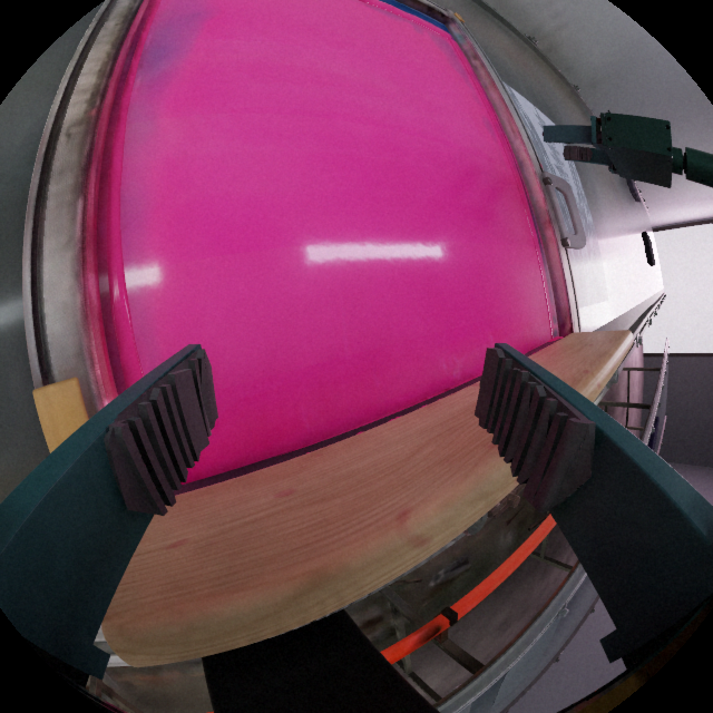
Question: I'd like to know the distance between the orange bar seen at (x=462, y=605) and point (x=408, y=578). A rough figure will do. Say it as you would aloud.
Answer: Twenty-four inches

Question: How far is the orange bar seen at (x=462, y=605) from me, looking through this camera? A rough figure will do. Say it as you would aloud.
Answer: Twenty-eight inches

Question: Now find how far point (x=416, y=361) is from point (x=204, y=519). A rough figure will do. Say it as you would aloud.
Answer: Seven inches

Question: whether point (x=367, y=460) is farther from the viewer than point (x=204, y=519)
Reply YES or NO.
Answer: YES

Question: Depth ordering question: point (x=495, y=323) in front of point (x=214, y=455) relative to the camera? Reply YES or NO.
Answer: NO

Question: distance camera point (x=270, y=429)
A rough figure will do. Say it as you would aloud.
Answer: Seven inches

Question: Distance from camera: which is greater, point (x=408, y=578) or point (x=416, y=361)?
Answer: Point (x=408, y=578)

